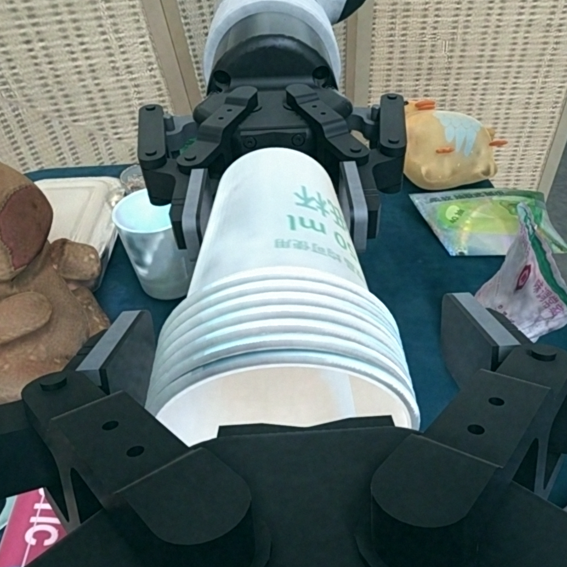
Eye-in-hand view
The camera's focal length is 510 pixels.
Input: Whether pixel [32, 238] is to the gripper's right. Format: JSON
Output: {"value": false}
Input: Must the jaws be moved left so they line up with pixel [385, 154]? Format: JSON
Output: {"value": false}
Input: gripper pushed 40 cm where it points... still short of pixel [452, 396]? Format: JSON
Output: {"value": false}
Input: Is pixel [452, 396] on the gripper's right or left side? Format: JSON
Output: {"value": "right"}
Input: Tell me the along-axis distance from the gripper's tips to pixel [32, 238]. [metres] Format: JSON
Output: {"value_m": 0.220}
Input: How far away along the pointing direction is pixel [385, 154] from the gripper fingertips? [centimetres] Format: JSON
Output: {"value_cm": 8.4}
